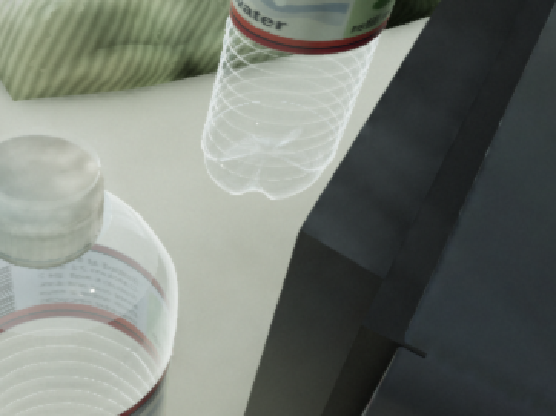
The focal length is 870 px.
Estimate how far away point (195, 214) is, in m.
0.424
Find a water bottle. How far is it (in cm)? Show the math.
Location: (312, 37)
Edge pixels: (229, 17), (376, 47)
Apparent size = √((376 − 229)² + (47 − 17)²) = 150 px
True size ≈ 6.5 cm
Distance = focal length × true size / apparent size = 870 × 6.5 / 150 = 37.7 cm
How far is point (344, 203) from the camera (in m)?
0.201
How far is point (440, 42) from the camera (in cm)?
24.2
